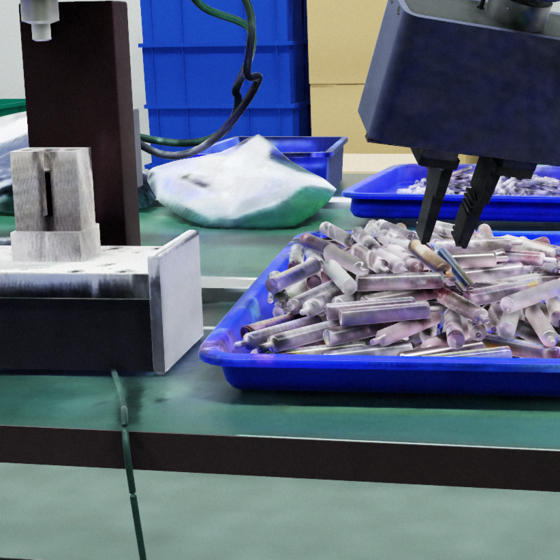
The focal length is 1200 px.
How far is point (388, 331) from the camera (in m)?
0.73
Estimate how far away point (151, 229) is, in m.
1.29
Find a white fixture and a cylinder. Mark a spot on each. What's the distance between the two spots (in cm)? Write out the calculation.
White fixture: pixel (48, 261), depth ≈ 79.9 cm
Cylinder: pixel (280, 345), depth ≈ 72.1 cm
Gap in the image plane ≈ 16.8 cm
Depth gap = 79.9 − 72.1 = 7.8 cm
Total distance = √(gap in the image plane² + depth gap²) = √(16.8² + 7.8²) = 18.5 cm
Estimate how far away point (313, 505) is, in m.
2.52
